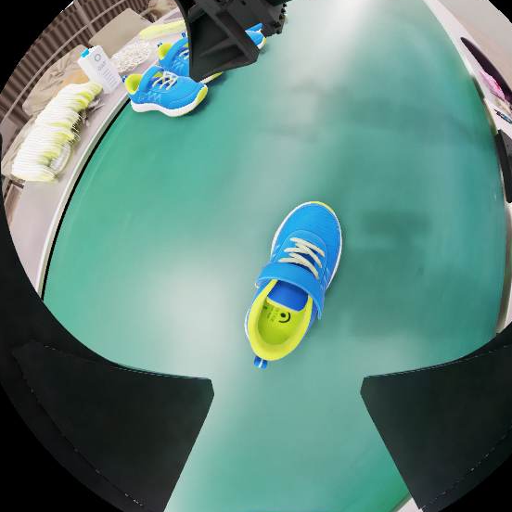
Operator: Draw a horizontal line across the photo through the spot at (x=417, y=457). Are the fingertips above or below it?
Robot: Above.
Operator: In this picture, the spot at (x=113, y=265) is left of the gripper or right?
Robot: Left.
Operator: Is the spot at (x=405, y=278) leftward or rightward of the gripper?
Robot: Right.
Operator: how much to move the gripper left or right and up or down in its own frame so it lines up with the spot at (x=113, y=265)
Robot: Left 23.6 centimeters, up 1.8 centimeters.
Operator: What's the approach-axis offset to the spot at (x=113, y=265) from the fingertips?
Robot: 15.6 centimeters.
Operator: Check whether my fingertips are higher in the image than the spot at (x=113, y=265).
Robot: No.
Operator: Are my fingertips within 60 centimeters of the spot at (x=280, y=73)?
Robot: Yes.
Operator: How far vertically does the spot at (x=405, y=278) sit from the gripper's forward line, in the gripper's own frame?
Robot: Up 0.4 centimeters.
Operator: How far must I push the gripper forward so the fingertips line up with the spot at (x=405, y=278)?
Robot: 15.8 centimeters.
